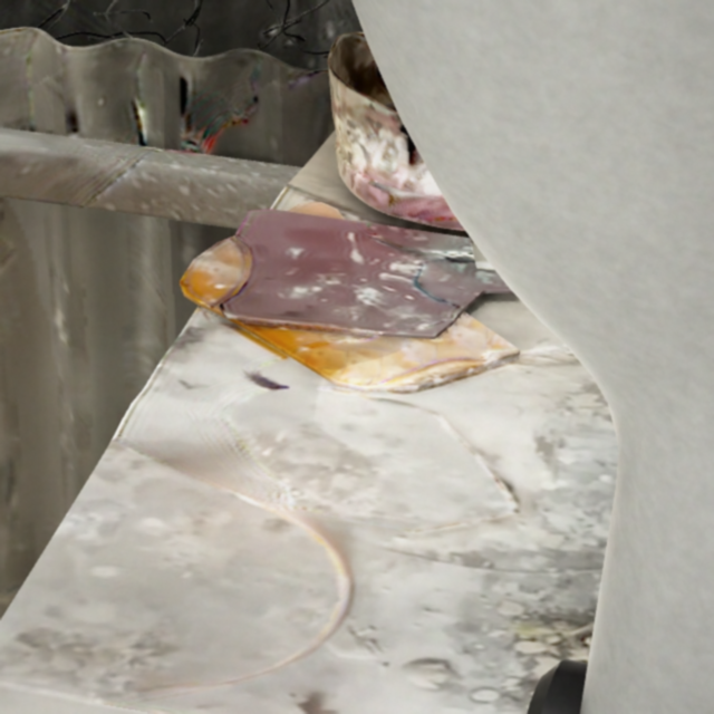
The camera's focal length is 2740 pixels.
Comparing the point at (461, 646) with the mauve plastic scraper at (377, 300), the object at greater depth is the mauve plastic scraper at (377, 300).
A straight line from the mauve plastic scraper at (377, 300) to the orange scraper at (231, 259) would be 8.7cm long.
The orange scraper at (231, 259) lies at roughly 138.5cm from the camera.
